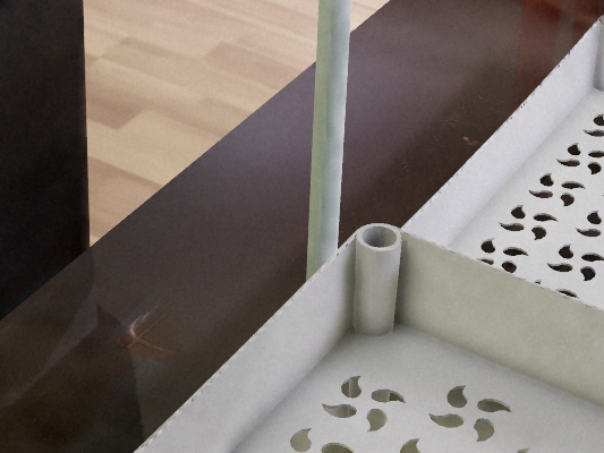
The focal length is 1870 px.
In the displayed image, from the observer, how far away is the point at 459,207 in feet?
3.112

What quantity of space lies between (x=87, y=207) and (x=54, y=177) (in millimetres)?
49

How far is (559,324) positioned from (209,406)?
0.450 ft

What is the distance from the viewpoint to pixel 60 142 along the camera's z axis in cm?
100.1

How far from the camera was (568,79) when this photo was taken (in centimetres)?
103.8

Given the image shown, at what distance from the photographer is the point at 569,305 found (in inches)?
26.81

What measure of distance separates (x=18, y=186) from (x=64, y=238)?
0.223ft

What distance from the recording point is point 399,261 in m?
0.711

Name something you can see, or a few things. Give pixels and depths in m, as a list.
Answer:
- white pole [325, 156]: 0.761 m

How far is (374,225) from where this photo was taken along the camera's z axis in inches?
28.02

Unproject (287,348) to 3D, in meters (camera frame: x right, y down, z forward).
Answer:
(-0.005, 0.045, 0.683)

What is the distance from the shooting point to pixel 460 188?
0.940 meters

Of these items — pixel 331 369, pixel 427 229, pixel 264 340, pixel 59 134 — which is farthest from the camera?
pixel 59 134

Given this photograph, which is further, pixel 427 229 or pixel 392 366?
pixel 427 229

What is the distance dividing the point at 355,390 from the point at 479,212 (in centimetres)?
25.4

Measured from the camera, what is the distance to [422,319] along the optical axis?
2.377 ft

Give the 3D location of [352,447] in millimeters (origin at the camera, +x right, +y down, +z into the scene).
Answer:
(18, 80, 674)

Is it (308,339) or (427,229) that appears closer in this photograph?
(308,339)
